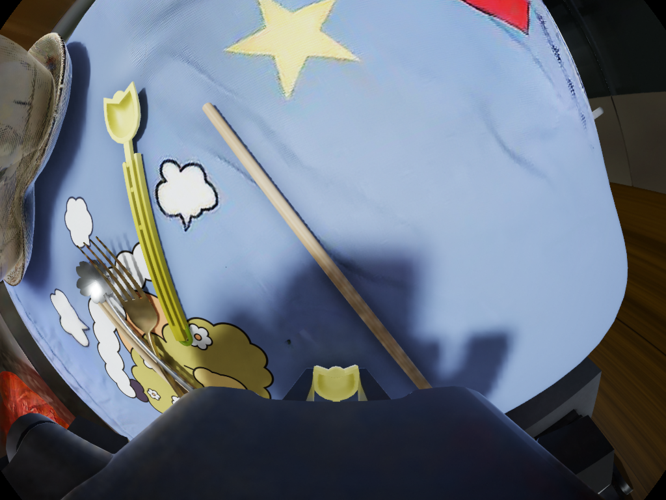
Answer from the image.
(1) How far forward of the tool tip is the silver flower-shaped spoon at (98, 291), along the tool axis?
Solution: I'd say 0.5 cm.
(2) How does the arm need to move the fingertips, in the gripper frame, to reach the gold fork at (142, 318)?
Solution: 11.3 cm left, 2.4 cm up and 0.8 cm forward, relative to the hand.
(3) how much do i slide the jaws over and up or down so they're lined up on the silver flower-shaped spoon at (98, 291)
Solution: The move is 14.5 cm left and 4.0 cm up.
